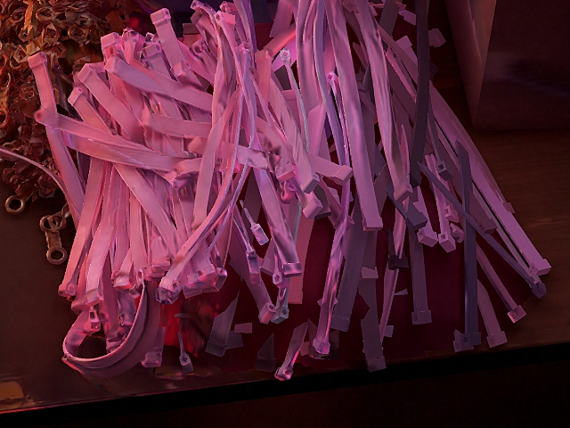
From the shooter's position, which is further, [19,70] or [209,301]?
[19,70]

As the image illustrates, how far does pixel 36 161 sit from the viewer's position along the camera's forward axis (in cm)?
247.3

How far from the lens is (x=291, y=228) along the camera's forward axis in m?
2.314

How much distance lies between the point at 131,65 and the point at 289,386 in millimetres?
357

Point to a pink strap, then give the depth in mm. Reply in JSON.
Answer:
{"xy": [237, 124], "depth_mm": 2323}

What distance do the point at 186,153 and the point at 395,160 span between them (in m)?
0.205

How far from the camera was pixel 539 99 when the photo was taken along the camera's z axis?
2.486 meters

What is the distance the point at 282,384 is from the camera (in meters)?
2.369

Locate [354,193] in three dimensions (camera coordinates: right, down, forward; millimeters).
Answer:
(67, -20, 2341)

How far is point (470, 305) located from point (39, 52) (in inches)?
19.91

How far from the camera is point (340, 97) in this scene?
2383 mm

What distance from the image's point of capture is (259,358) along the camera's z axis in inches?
92.66

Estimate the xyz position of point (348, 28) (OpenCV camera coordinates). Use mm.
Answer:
(65, -187, 2442)

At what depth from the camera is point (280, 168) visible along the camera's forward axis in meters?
2.285

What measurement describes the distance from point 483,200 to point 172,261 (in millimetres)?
351

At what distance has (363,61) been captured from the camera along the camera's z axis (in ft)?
7.965
